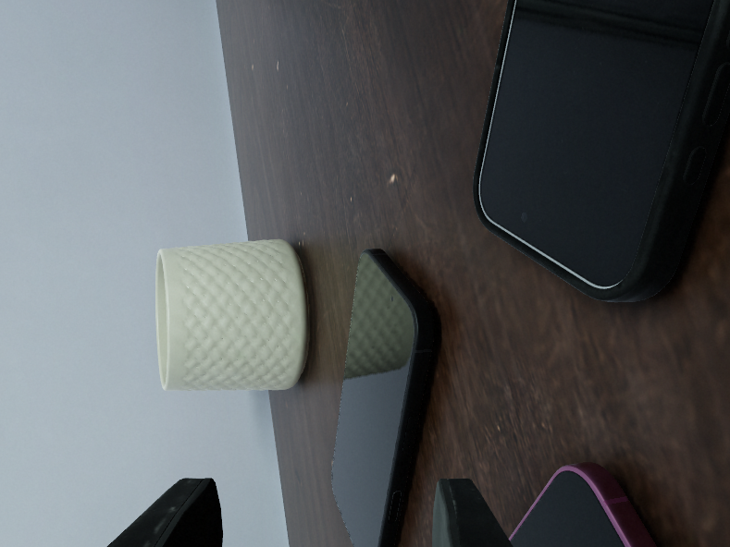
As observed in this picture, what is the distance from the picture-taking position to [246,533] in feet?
1.689

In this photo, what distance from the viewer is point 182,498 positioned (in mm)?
90

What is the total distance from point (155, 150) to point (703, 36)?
0.599 meters

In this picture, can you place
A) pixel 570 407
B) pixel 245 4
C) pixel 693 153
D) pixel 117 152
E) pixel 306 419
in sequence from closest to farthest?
pixel 693 153 < pixel 570 407 < pixel 306 419 < pixel 245 4 < pixel 117 152

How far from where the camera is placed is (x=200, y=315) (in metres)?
0.387

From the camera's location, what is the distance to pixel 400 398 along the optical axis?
26.1 cm

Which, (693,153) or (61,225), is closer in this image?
(693,153)

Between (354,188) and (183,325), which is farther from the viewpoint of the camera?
(183,325)

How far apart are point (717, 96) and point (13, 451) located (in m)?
0.519

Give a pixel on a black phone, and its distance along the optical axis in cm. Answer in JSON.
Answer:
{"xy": [381, 378], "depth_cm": 28.0}

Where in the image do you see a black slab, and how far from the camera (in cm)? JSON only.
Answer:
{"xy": [656, 251], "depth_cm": 13.8}

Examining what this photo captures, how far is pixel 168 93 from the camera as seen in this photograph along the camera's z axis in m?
0.691

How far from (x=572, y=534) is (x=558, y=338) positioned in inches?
2.08

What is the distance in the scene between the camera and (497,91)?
0.629ft

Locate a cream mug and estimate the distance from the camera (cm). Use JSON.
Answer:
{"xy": [218, 345], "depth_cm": 39.3}

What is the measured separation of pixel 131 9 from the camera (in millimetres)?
728

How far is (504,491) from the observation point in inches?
8.41

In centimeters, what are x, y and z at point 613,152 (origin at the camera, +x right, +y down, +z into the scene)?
(5.7, -2.7, 14.8)

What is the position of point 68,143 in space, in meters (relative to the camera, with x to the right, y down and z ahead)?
(-0.277, -0.121, 0.626)

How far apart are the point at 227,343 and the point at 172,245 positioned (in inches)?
9.73
